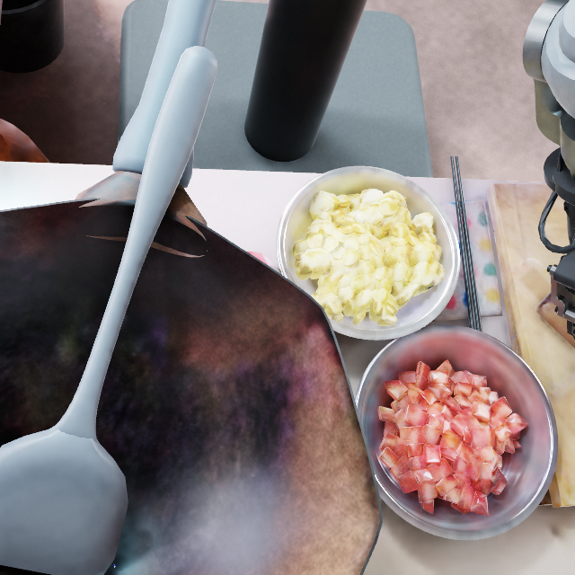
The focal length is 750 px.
* **camera range to the grey spatula located at [41, 491]:** 44 centimeters
* **proximity winner the point at [403, 421] vs the point at [435, 190]:** The point at [403, 421]
* **camera range to the polka dot cloth located at [480, 259]:** 76 centimeters
* **the scrambled egg located at [332, 207] range from camera:** 72 centimeters
* **more remote of the point at [145, 281] and the point at [305, 79]:** The point at [305, 79]
* **the point at [357, 551] z distance from camera:** 42 centimeters
* **point-to-point distance the grey spatula located at [41, 491]–the scrambled egg located at [332, 207]:** 39 centimeters
* **the point at [365, 69] camera depth:** 142 centimeters
